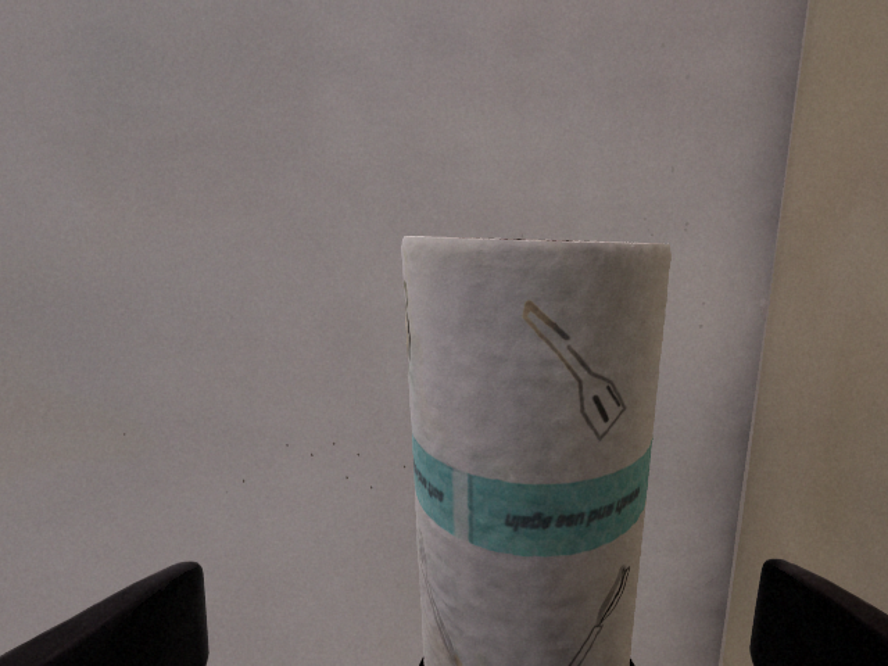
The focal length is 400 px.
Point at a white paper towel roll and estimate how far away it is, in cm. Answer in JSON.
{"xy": [544, 570], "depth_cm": 10.6}
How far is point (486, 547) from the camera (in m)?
0.108
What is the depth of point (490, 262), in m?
0.089
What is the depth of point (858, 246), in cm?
29.0
